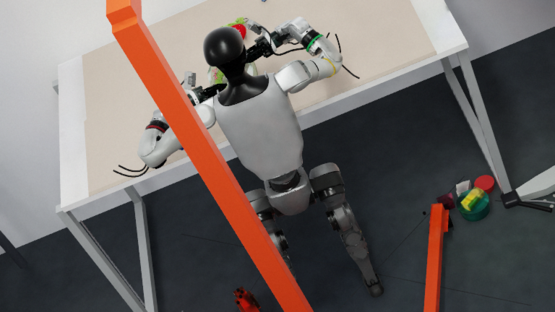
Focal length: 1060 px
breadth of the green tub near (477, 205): 0.1 m
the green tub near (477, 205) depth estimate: 3.7 m
